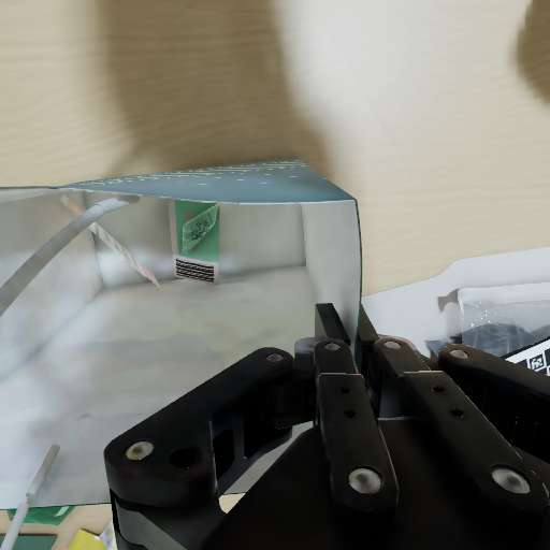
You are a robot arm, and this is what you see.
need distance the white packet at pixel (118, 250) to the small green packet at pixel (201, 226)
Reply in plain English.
Just about 82 mm.
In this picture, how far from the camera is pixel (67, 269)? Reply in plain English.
The camera is 341 mm from pixel (67, 269).
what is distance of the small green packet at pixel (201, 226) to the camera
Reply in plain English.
It's 308 mm away.
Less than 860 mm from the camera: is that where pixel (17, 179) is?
Yes.
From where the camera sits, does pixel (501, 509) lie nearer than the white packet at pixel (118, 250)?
Yes.
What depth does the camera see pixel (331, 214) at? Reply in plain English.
186 mm or so.
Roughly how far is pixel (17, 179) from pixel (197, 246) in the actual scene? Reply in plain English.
Best guess: 189 mm.
